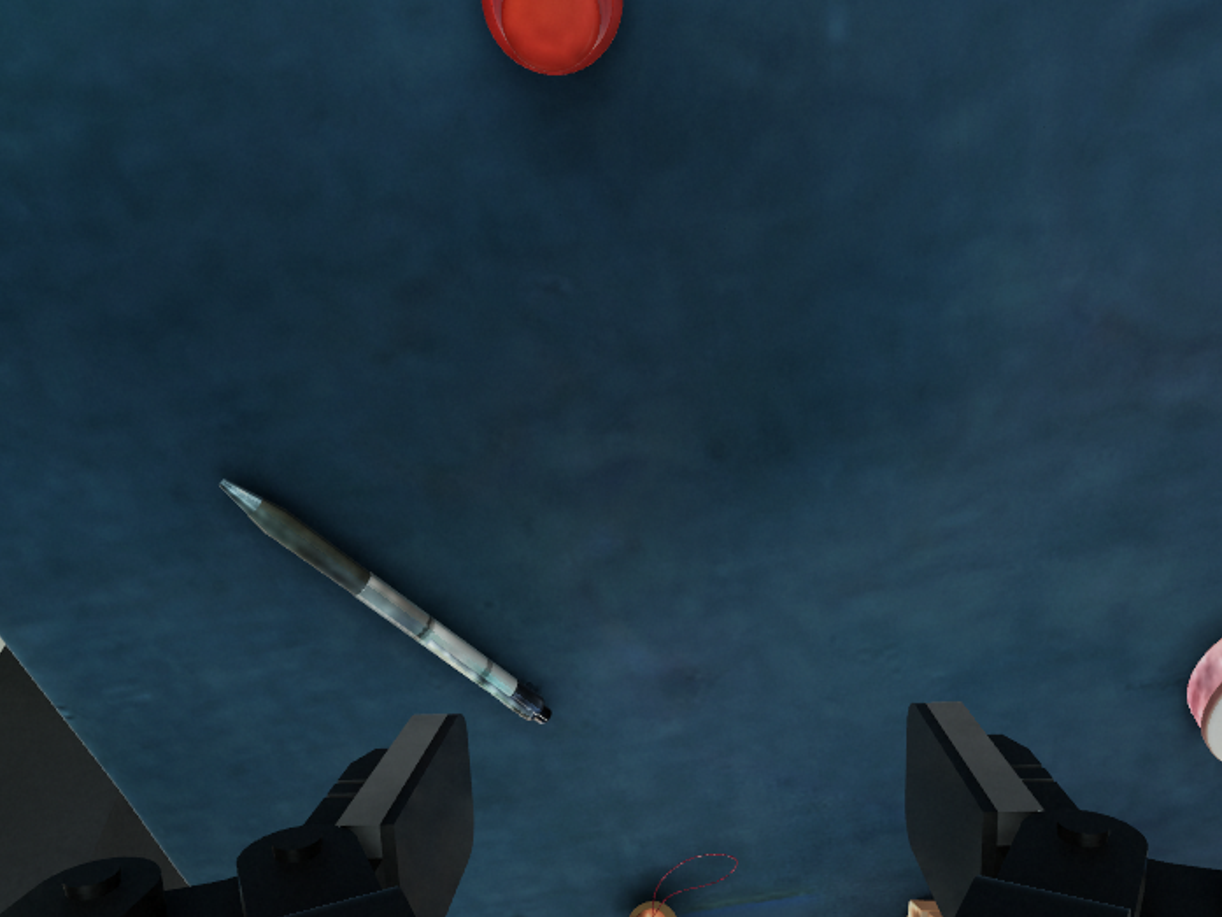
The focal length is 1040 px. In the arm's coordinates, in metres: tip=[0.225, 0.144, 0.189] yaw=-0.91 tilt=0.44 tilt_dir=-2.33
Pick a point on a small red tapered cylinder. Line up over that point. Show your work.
Small red tapered cylinder: at (561, 20)
Where the gripper would land: (630, 275)
Error right in the picture ≈ -0.012 m
Error up in the picture ≈ 0.070 m
Picture right, in the arm's axes = (cos(yaw), sin(yaw)) = (cos(-0.91), sin(-0.91)) = (0.614, -0.790)
Picture up, in the arm's axes = (-sin(yaw), cos(yaw)) = (0.790, 0.614)
Move = error right × picture right + error up × picture up = -0.012 × (0.614, -0.790) + 0.070 × (0.790, 0.614) = (0.048, 0.052) m
Goal = tip + move = (0.225, 0.144) + (0.048, 0.052) = (0.273, 0.196) m
Distance to move = √(0.048² + 0.052²) = 0.071 m
Lined up before the move (within 0.02 m)? 0.071 ≥ 0.02, so no
